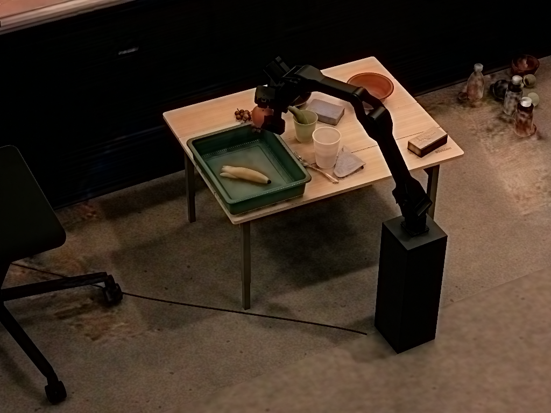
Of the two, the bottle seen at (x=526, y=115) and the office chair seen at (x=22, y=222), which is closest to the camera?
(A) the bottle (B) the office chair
B
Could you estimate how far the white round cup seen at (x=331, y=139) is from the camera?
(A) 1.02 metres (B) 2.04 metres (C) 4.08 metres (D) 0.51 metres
C
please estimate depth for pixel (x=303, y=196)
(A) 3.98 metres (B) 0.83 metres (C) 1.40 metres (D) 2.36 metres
A
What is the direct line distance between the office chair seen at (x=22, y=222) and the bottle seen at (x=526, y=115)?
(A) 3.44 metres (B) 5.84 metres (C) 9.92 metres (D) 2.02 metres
D
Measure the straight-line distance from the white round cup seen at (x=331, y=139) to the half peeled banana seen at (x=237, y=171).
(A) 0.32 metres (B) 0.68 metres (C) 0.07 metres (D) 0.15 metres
A
